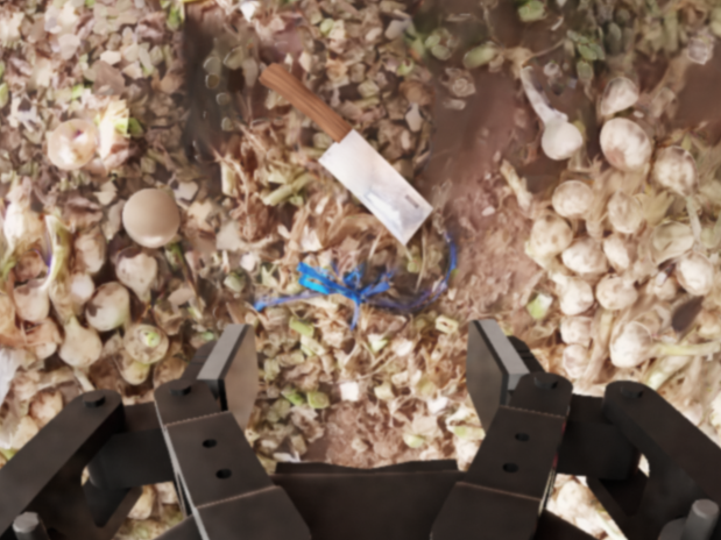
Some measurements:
Estimate depth: the cleaver seen at (350, 150). Report lengths in inches.
About 21.9 inches.
Find the distance between pixel (228, 409) and the camera. Report lengths in inches.
About 4.8 inches.
Less than 10 inches between the lens and the white garlic bulb seen at (556, 126)? Reply YES or NO.
NO.
Who's farther from the camera here, pixel (145, 298) or pixel (181, 443)?
Pixel (145, 298).
Is pixel (288, 63) set back farther from the camera than pixel (630, 424)? Reply YES or NO.
YES.
Estimate how far from the lens pixel (197, 82) is. Report lengths in inches.
About 22.1 inches.
